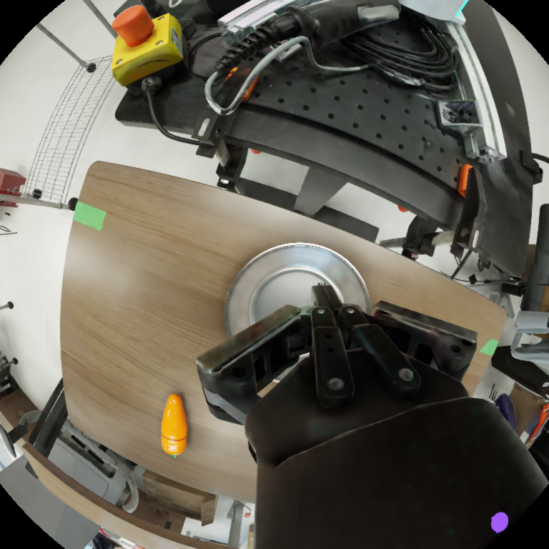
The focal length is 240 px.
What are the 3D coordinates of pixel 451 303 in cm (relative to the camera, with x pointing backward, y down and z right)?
(-23.2, 3.5, 21.5)

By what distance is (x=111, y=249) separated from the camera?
0.229 m

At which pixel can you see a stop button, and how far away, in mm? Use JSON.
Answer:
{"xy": [140, 59], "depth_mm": 143}

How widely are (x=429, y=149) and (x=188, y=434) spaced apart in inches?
17.69

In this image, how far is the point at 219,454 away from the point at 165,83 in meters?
0.480

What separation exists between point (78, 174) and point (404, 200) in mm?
1426

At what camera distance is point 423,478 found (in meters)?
0.021

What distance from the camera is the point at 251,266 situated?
208 mm

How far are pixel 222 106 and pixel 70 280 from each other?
0.281m

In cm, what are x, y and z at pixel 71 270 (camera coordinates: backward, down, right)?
(-23.2, -0.5, -26.6)

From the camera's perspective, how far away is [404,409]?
6.0 centimetres

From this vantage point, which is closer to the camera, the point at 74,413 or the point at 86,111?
the point at 74,413

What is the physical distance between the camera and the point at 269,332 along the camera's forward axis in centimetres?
10.0

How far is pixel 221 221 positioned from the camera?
22.5 centimetres

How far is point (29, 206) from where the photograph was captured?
35.16 inches

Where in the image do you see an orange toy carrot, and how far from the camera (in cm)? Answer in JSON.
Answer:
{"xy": [168, 443], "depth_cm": 22.0}

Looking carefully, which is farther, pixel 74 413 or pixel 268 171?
pixel 268 171

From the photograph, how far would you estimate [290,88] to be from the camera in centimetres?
18.7

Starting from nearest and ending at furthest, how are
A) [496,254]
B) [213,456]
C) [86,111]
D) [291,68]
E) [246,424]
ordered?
[246,424] < [291,68] < [496,254] < [213,456] < [86,111]
